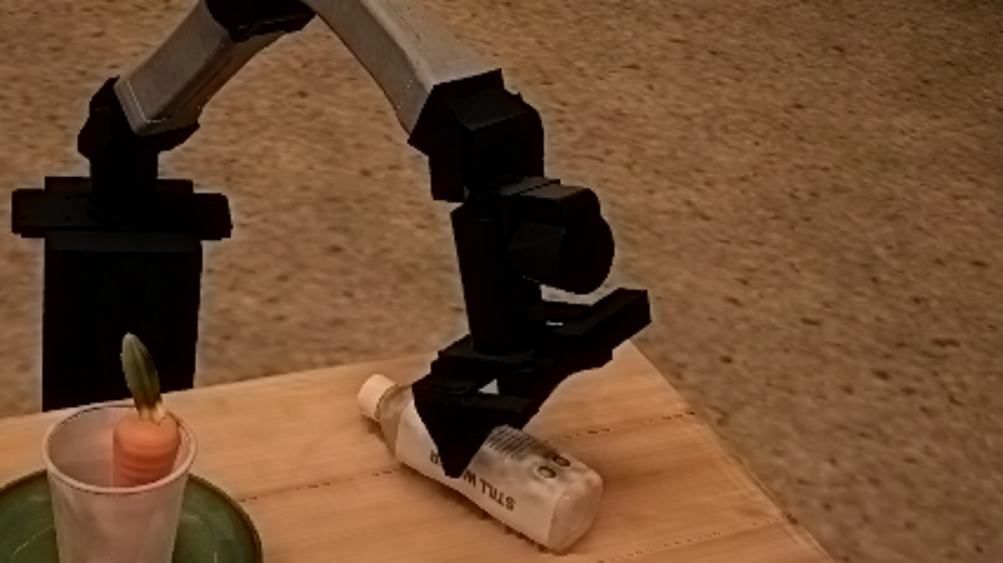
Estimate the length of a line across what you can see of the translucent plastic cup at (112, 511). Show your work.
Real size: about 8.1 cm
Edges: (51, 497), (176, 526)
Size in the image = sqrt((176 - 51)^2 + (526 - 497)^2) = 128 px
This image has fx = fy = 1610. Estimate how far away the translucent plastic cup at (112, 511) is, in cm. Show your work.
Distance from the camera = focal length * real size / size in the image = 1610 * 8.1 / 128 = 101.9 cm
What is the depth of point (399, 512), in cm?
123.0
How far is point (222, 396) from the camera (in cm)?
131.5
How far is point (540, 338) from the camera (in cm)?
118.4
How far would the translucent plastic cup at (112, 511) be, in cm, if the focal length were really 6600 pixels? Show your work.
Distance from the camera = focal length * real size / size in the image = 6600 * 8.1 / 128 = 417.7 cm
